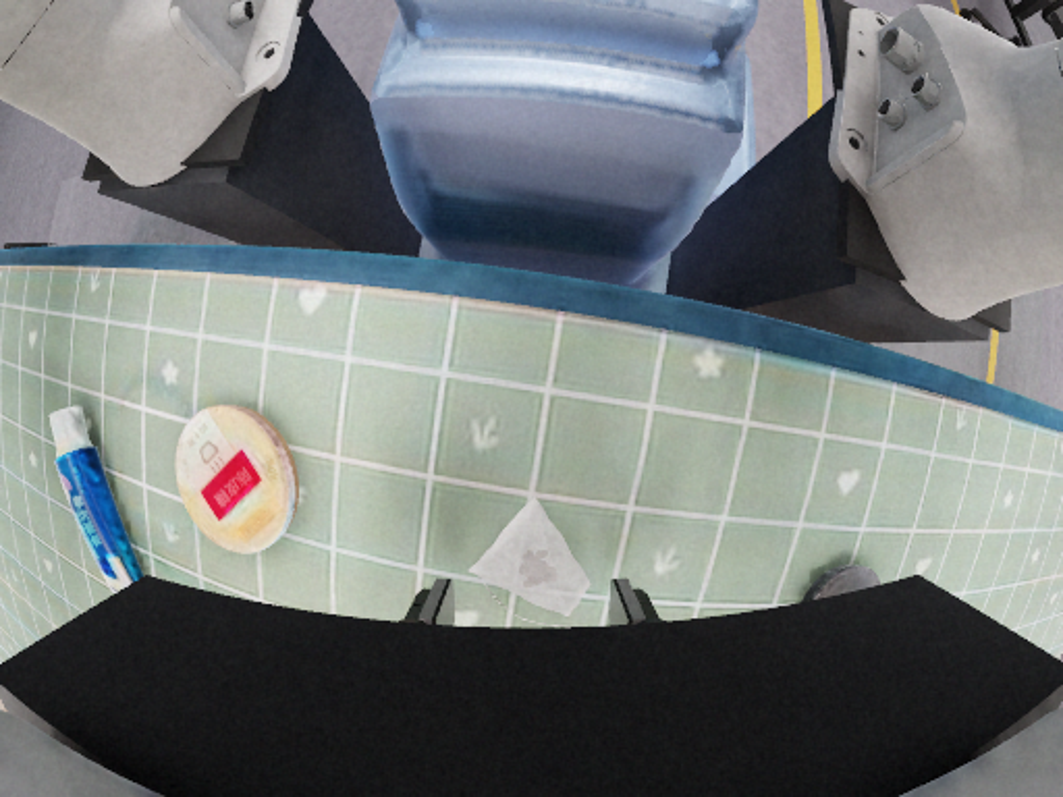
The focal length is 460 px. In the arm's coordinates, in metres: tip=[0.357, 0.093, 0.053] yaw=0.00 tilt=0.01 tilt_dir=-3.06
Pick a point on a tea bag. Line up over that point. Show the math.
Tea bag: at (555, 586)
Going straight down, the gripper lands at: (532, 580)
Offset right in the picture ≈ 0.011 m
Offset up in the picture ≈ -0.002 m
Picture right, in the arm's axes = (cos(yaw), sin(yaw)) = (cos(0.00), sin(0.00)) = (1.000, 0.000)
Picture up, in the arm's axes = (-sin(yaw), cos(yaw)) = (0.000, 1.000)
Move = offset right · picture right + offset up · picture up = 0.011 · (1.000, 0.000) + (-0.002) · (0.000, 1.000) = (0.011, -0.002) m
Goal = tip + move = (0.357, 0.093) + (0.011, -0.002) = (0.368, 0.091) m
Length of the move = √(0.011² + (-0.002)²) = 0.011 m
Lined up already (within 0.02 m)? 0.011 < 0.02, so yes
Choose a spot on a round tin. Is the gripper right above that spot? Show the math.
Round tin: at (221, 465)
Going straight down, the gripper lands at: (532, 580)
Offset right in the picture ≈ -0.162 m
Offset up in the picture ≈ 0.049 m
Picture right, in the arm's axes = (cos(yaw), sin(yaw)) = (cos(0.00), sin(0.00)) = (1.000, 0.000)
Picture up, in the arm's axes = (-sin(yaw), cos(yaw)) = (0.000, 1.000)
Move = offset right · picture right + offset up · picture up = -0.162 · (1.000, 0.000) + 0.049 · (0.000, 1.000) = (-0.162, 0.049) m
Goal = tip + move = (0.357, 0.093) + (-0.162, 0.049) = (0.195, 0.142) m
Length of the move = √((-0.162)² + 0.049²) = 0.169 m
Lined up (within 0.02 m)? 0.169 ≥ 0.02, so no
